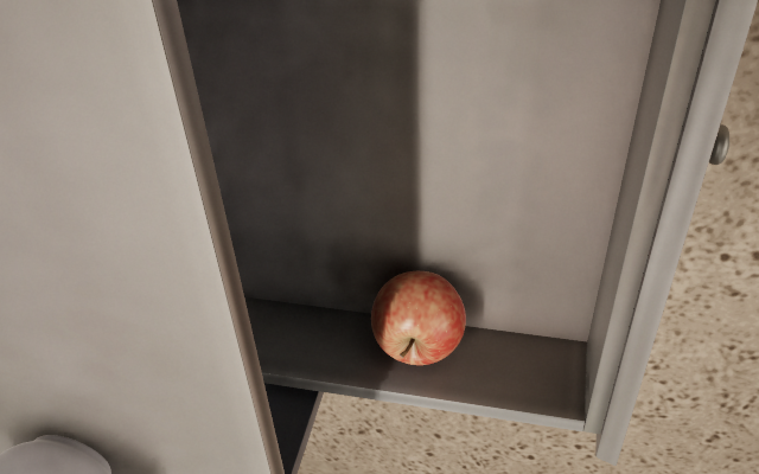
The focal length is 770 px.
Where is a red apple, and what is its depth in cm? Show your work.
Position in the image: (420, 333)
Edges: (371, 318), (466, 318)
Size in pixels = 466 - 371 = 95 px
Real size ≈ 7.9 cm
Distance = focal length × real size / size in pixels = 770 × 7.9 / 95 = 64.0 cm
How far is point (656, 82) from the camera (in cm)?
45.2
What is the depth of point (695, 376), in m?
1.516
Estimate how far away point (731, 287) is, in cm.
134.4
